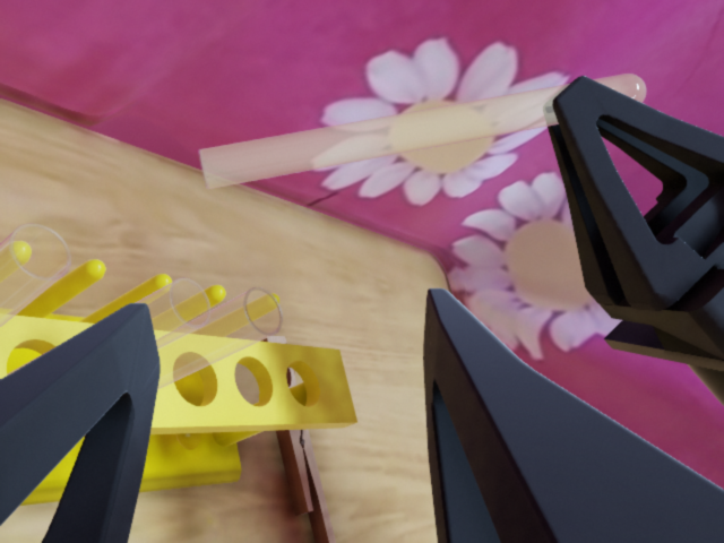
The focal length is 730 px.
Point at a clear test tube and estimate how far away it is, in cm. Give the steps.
Location: (532, 113)
Edge pixels: (201, 169), (553, 107)
Span in the image = sqrt((553 - 201)^2 + (169 - 107)^2) = 357 px
Physical span ≈ 12.1 cm
Depth = focal length * physical span / span in the image = 730 * 12.1 / 357 = 24.7 cm
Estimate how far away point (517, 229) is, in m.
0.66
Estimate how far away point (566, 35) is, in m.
0.41
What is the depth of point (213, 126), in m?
0.47
